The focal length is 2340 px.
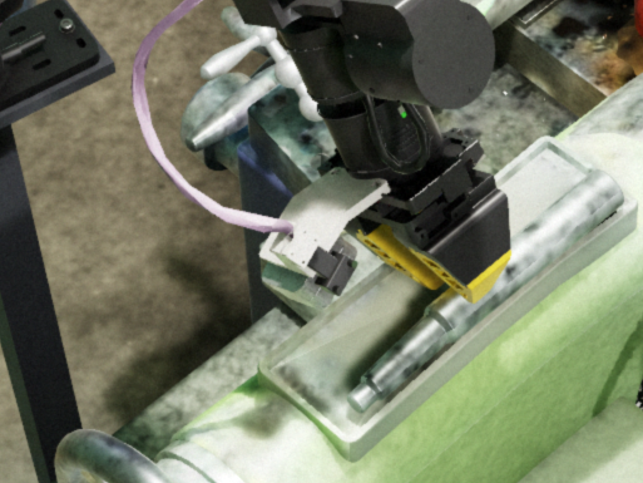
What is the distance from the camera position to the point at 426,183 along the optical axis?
1.30m

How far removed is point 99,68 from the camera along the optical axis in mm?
1764

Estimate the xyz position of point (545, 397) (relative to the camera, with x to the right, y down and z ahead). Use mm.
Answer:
(145, 101, 1515)

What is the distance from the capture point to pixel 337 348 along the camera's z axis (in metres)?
1.38

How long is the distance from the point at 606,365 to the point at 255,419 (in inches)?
11.80

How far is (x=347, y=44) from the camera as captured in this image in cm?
124.7

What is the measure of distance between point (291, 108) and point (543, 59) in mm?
196

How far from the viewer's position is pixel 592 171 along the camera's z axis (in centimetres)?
142.6

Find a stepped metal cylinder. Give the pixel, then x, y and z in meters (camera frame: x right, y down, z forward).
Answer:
(414, 354), at (0.054, 0.065, 1.357)

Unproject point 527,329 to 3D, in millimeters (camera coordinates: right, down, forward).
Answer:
(124, 53, 1419)

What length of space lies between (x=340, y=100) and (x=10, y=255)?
66.9 cm

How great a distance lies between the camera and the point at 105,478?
4.282ft

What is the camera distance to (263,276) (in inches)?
52.38

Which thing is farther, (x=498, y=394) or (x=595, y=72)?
(x=595, y=72)

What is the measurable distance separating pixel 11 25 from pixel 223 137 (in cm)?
19.7

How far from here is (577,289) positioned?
56.48 inches

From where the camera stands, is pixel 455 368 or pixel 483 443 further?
pixel 483 443
